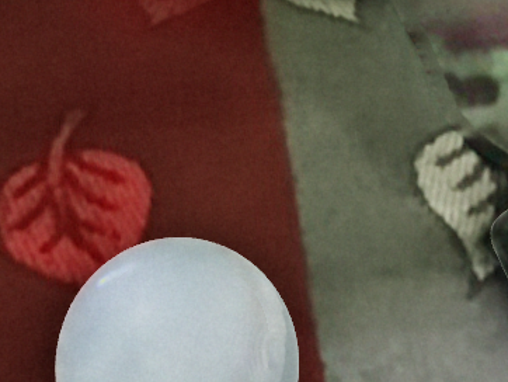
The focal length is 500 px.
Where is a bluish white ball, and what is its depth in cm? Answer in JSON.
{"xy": [170, 350], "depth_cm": 9.7}
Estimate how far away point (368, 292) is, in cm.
15.2
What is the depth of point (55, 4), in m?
0.186
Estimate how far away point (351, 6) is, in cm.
19.1
